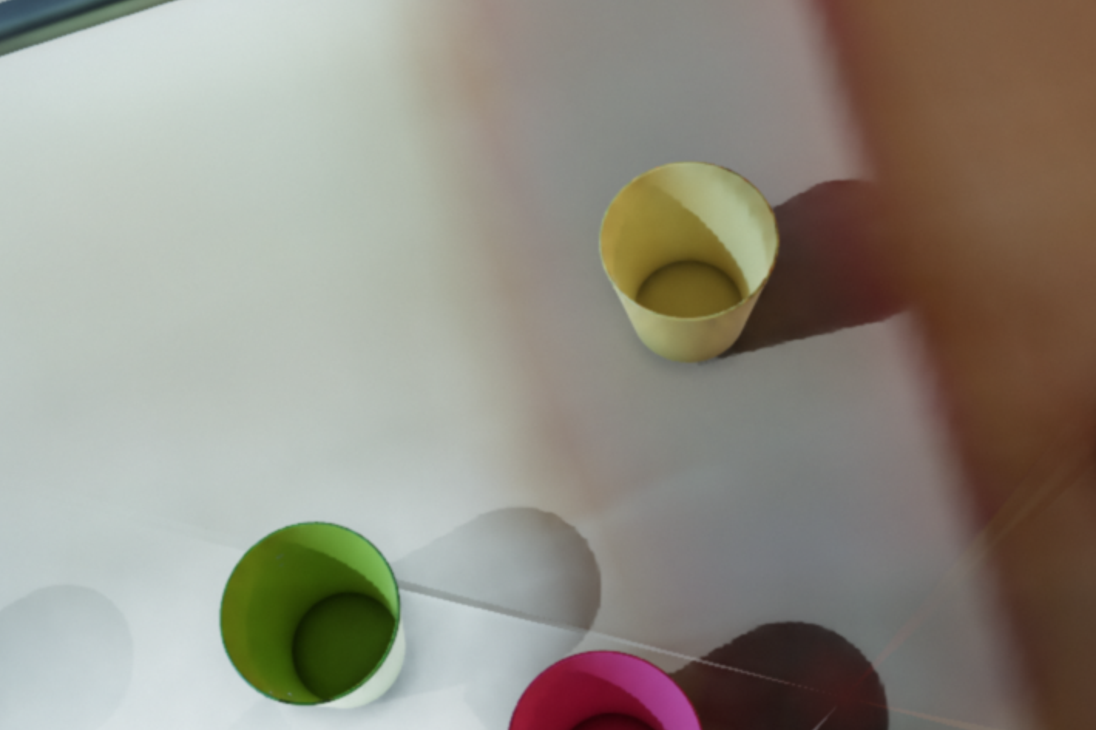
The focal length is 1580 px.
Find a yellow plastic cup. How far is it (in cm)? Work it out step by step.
Pixel: (667, 246)
Endpoints: (639, 337), (726, 168)
Size in the image = √((726 - 639)² + (337 - 168)²) = 190 px
Real size ≈ 8.8 cm
Distance = focal length × real size / size in the image = 1580 × 8.8 / 190 = 73.2 cm
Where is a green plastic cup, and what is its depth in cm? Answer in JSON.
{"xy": [301, 645], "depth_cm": 71.8}
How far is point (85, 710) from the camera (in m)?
0.728
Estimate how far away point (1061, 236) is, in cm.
72.8
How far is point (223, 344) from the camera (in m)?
0.787
